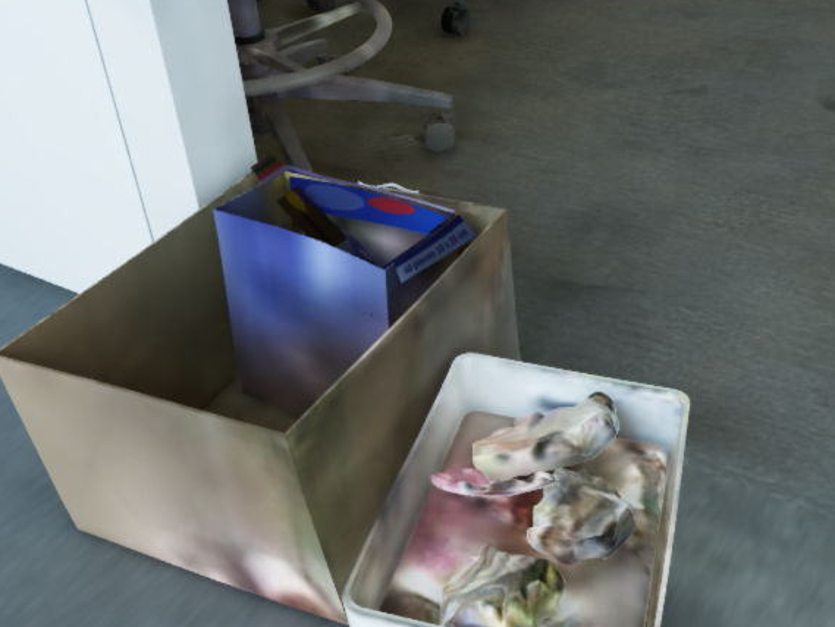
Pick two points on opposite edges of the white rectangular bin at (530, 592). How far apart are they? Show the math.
True span ≈ 29.3 cm
Opposite edges: (375, 522), (667, 580)
Span in pixels = √((667 - 375)² + (580 - 522)²) = 298 px
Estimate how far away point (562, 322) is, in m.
1.445
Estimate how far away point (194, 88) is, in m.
1.183
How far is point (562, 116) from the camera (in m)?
1.965
